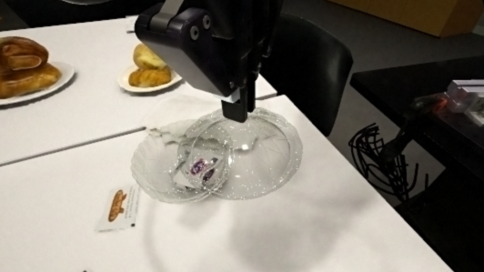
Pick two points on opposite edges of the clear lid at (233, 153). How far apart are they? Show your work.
True size: about 12.2 cm
Opposite edges: (177, 155), (302, 152)
Apparent size = sqrt((302 - 177)^2 + (155 - 152)^2) = 125 px
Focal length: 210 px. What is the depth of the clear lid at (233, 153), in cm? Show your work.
Depth = focal length * true size / apparent size = 210 * 12.2 / 125 = 20.5 cm
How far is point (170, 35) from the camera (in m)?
0.088
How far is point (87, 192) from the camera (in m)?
0.291
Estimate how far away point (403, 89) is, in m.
0.477
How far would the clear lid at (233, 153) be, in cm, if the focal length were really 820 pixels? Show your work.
Depth = focal length * true size / apparent size = 820 * 12.2 / 125 = 80.0 cm
